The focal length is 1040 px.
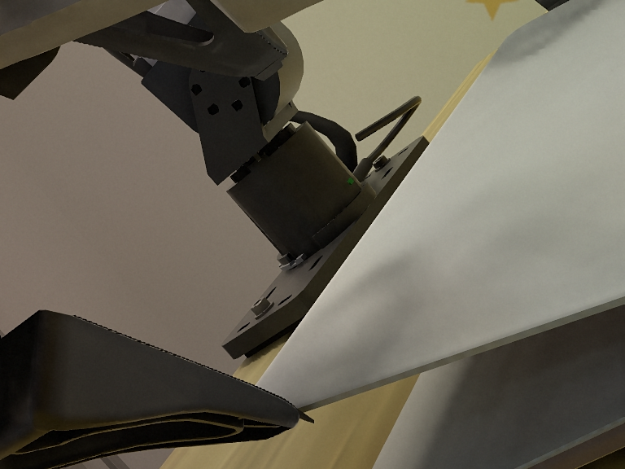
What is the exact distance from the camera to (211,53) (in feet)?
0.876

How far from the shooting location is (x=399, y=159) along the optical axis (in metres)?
0.654

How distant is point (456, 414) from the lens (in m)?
0.265

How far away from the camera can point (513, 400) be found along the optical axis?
0.246 m

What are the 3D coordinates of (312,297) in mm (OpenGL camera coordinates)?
(0, -31, -518)

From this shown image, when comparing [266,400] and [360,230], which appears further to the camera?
[360,230]

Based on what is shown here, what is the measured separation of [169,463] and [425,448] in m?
0.251

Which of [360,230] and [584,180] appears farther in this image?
[360,230]

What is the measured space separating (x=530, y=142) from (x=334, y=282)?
7.0cm

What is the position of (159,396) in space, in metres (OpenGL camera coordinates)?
(-0.027, -0.029, -0.185)

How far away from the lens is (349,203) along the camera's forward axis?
58.1 centimetres

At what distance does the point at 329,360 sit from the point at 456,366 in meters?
0.067

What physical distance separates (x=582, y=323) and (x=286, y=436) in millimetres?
163

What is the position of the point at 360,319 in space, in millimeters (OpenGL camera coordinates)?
(12, -21, -252)

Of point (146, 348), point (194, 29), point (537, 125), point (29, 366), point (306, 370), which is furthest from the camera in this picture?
point (537, 125)

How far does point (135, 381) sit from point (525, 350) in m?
0.121

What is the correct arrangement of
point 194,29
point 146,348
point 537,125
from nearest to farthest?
point 146,348
point 194,29
point 537,125

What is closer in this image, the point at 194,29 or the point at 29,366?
the point at 29,366

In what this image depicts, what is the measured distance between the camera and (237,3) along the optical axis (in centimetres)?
15.1

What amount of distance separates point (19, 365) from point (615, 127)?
167 mm

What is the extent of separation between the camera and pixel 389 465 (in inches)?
10.65

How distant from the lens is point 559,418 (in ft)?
0.722

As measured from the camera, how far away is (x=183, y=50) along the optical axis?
266 millimetres
